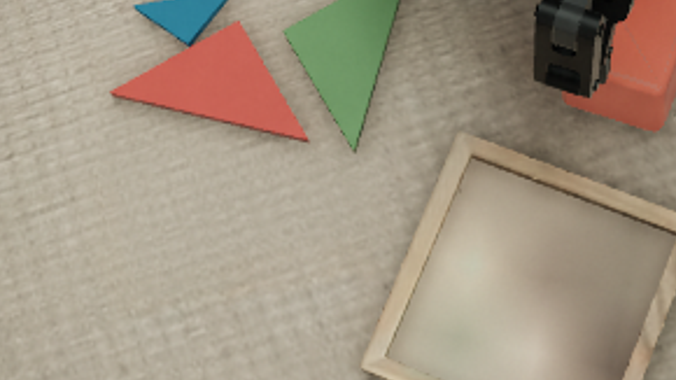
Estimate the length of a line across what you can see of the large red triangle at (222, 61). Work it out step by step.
Actual size ~ 4.9 cm
Opposite edges: (209, 118), (231, 23)
Size in pixels = sqrt((231 - 209)**2 + (118 - 23)**2) = 98 px
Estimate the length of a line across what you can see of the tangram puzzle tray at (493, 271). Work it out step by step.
Actual size ~ 12.1 cm
Opposite edges: (408, 251), (655, 346)
Size in pixels = sqrt((655 - 408)**2 + (346 - 251)**2) = 265 px
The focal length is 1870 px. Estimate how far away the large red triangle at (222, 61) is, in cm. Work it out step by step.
Distance = focal length * actual size / size in pixels = 1870 * 4.9 / 98 = 93.5 cm
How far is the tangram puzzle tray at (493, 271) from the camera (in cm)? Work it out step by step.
Distance = focal length * actual size / size in pixels = 1870 * 12.1 / 265 = 85.4 cm
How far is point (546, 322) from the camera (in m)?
0.857
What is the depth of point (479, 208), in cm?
87.9
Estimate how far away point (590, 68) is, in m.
0.733
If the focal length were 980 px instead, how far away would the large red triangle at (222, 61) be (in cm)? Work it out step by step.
Distance = focal length * actual size / size in pixels = 980 * 4.9 / 98 = 49.0 cm
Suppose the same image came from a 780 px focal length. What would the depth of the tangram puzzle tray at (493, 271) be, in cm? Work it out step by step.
Distance = focal length * actual size / size in pixels = 780 * 12.1 / 265 = 35.6 cm
